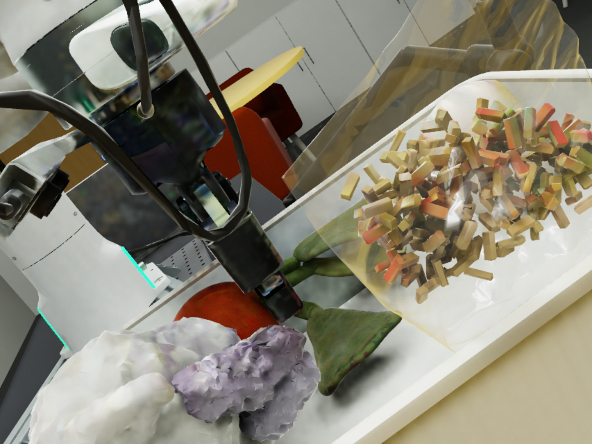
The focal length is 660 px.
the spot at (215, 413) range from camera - 31.0 cm
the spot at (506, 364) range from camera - 23.6 cm
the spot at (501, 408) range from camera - 24.3 cm
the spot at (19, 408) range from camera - 106.3 cm
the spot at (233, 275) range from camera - 39.9 cm
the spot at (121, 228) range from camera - 139.4 cm
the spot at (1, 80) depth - 82.1 cm
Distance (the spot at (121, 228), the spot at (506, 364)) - 124.0 cm
